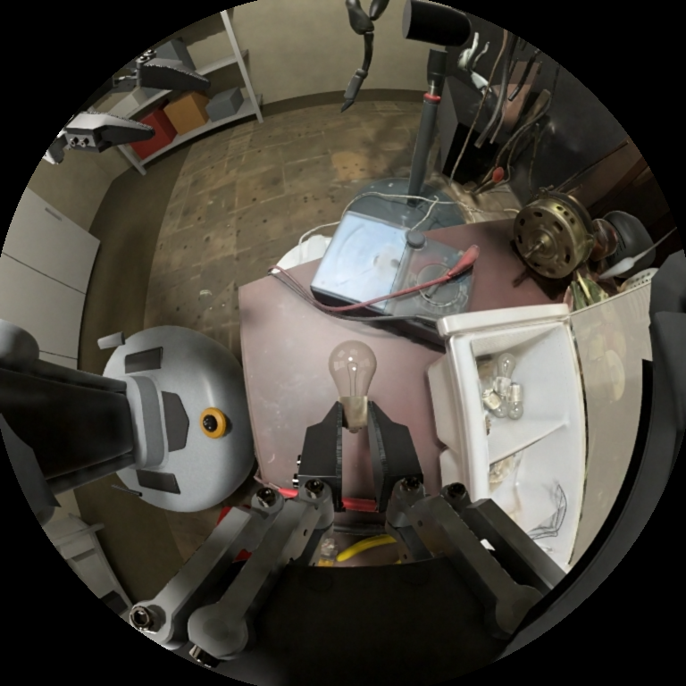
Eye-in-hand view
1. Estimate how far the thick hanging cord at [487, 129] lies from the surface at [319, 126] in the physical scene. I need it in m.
Approximately 1.339 metres.
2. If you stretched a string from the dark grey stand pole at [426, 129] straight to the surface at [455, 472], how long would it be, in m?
Approximately 0.701 metres.
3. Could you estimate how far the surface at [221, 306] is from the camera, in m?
Approximately 0.808 metres.
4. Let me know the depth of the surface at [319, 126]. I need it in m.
Approximately 1.011 metres.
